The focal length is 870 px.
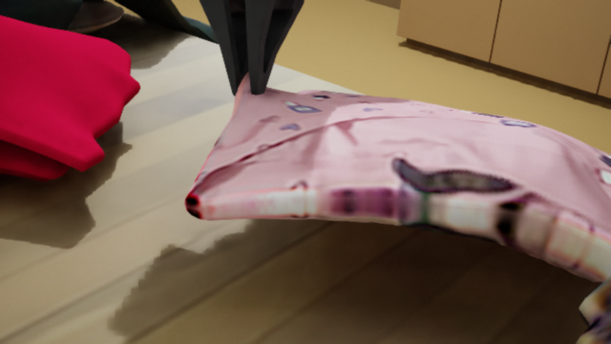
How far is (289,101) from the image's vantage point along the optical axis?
0.541 meters

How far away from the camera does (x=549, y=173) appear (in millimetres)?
462

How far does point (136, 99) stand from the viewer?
2.449 ft

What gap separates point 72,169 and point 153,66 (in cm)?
22.5

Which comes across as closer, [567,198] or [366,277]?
[567,198]

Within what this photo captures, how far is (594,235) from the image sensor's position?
1.431 feet

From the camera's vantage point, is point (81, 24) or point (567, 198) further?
point (81, 24)

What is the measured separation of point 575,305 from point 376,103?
17.4cm

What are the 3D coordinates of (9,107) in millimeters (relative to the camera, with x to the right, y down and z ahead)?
(-191, -42, 563)

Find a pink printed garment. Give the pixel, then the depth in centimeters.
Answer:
(532,168), 46.4 centimeters

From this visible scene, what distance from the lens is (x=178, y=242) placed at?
1.790 ft

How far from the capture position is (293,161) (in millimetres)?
471

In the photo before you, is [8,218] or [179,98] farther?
[179,98]

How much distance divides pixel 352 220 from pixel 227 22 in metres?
0.145

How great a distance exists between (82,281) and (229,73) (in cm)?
15.2

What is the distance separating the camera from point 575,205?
44.7 centimetres

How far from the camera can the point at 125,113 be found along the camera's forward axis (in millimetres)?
719

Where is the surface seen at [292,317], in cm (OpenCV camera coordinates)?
(-0.7, 8.1, 48.5)
